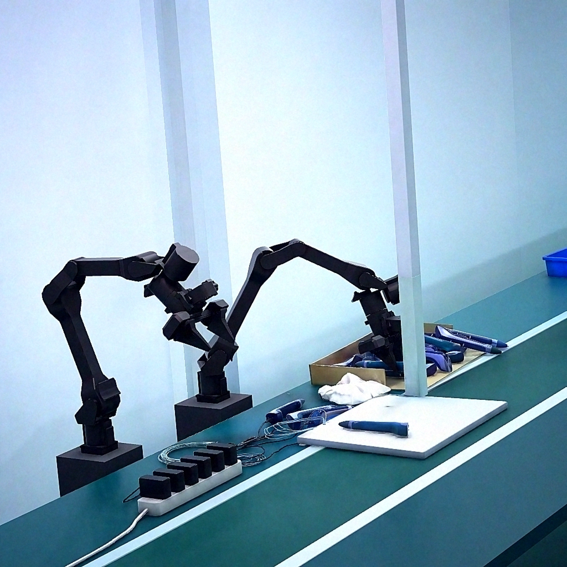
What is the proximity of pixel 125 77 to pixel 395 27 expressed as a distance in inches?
78.88

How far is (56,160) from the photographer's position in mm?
5645

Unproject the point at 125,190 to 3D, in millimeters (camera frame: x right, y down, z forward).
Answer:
(-534, -315, 5953)

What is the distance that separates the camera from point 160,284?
12.509ft

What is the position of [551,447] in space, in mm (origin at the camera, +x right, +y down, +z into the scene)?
(577, 352, 3789)

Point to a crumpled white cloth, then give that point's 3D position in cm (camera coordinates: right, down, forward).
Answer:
(353, 391), at (16.9, 26.1, 425.7)

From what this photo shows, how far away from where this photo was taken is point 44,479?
5.658 m

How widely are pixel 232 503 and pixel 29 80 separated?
233.3 centimetres

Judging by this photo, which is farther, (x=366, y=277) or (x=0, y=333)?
(x=0, y=333)

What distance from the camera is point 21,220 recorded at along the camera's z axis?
18.086 ft

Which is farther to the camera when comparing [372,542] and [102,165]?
[102,165]

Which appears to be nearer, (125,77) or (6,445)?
(6,445)

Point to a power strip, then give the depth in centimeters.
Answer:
(202, 473), 364.6 centimeters

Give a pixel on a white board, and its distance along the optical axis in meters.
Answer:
(434, 422), 3.992 meters

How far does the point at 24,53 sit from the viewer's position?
18.018 ft

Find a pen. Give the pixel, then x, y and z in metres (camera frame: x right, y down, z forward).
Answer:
(465, 341), at (0.478, 0.154, 4.635)

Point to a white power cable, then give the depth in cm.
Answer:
(121, 535), 340.5 cm

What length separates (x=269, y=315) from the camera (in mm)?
6382

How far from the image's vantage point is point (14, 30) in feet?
17.876

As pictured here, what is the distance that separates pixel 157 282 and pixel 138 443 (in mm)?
2333

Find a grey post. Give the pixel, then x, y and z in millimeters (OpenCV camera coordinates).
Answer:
(392, 55), at (254, -531, 4110)

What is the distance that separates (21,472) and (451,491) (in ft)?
7.678

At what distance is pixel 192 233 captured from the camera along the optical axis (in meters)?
6.102
